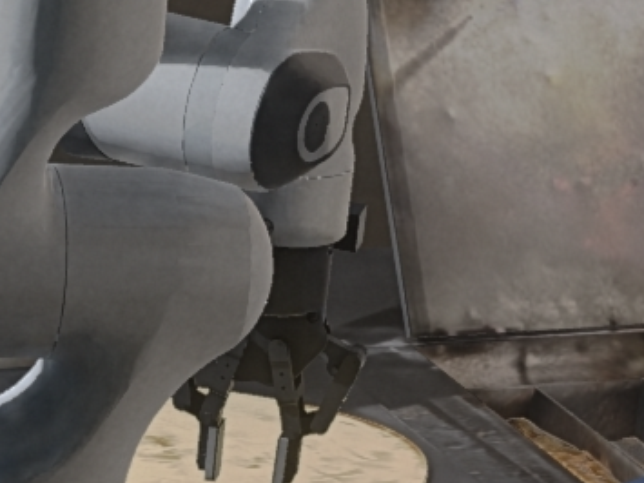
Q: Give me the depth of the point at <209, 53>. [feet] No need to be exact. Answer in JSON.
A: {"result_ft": 12}
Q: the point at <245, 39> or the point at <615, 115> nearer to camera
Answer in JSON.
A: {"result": "point at <245, 39>"}
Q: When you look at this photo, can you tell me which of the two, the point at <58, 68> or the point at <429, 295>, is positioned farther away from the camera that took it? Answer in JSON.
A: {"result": "point at <429, 295>"}
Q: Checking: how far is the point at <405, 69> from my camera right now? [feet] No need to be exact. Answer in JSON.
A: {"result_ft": 15}
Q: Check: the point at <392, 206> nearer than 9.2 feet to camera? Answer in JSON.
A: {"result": false}
